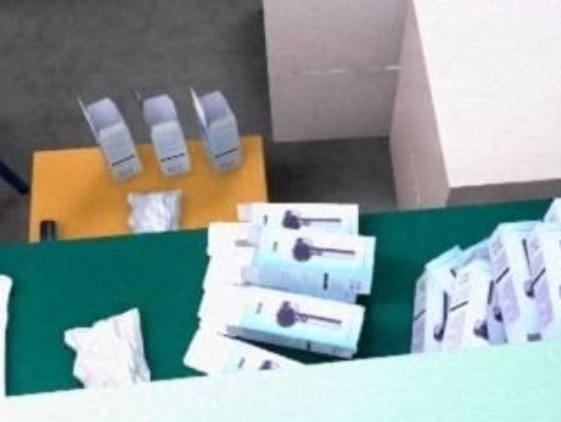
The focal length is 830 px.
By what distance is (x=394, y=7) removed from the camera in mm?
1801

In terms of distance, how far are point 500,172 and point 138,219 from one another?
27.32 inches

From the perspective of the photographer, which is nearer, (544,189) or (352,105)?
(544,189)

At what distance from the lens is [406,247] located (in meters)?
1.277

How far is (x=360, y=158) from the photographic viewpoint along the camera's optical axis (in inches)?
87.42

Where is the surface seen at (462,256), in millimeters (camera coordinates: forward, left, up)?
(1203, -267, -67)

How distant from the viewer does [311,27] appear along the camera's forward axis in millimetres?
1841

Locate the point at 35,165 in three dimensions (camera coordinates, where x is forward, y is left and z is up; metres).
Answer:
(1.747, 0.486, 0.090)

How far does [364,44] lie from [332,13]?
134 millimetres

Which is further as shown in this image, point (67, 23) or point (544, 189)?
point (67, 23)

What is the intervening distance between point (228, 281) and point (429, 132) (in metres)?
0.622

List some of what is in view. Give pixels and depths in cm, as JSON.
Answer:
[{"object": "carton", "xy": [224, 130], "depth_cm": 160.5}]

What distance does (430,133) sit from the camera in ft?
5.316

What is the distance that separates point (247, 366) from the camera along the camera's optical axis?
1139 millimetres

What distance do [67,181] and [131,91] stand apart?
2.196 ft

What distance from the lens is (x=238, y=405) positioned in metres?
0.639

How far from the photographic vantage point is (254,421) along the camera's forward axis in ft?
2.076
